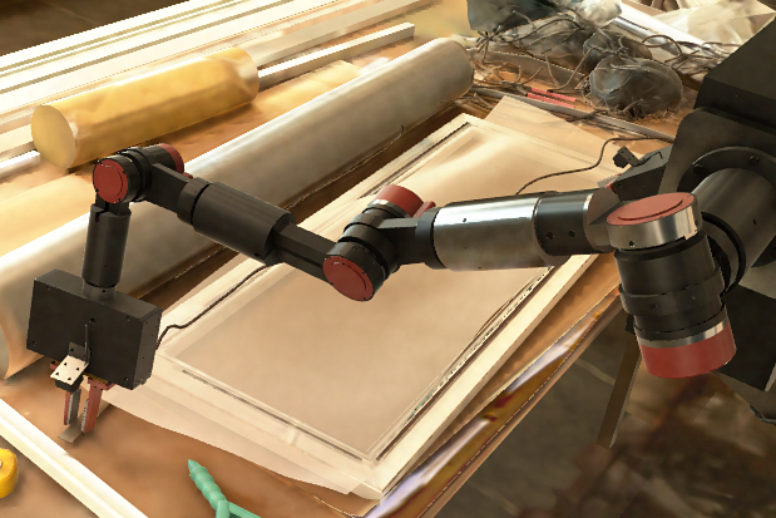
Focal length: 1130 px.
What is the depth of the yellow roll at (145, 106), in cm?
187.8
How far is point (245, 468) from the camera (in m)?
1.292
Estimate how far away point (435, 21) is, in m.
2.631
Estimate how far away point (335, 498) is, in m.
1.263
